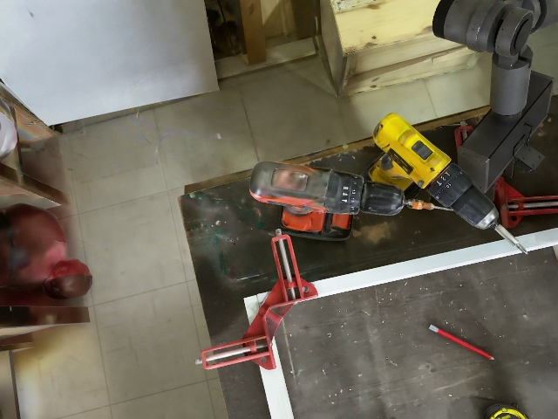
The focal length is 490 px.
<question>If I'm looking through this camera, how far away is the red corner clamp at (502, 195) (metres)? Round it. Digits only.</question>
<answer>0.8</answer>
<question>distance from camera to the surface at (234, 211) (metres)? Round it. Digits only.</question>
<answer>0.8</answer>
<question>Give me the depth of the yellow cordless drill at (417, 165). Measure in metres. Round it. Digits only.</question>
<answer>0.6</answer>
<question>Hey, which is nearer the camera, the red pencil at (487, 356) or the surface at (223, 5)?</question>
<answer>red pencil at (487, 356)</answer>
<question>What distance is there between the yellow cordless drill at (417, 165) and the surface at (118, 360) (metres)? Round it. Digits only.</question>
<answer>1.4</answer>
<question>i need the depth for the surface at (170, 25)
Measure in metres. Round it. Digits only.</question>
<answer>1.5</answer>
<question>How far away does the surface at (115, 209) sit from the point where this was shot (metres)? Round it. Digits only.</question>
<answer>1.8</answer>
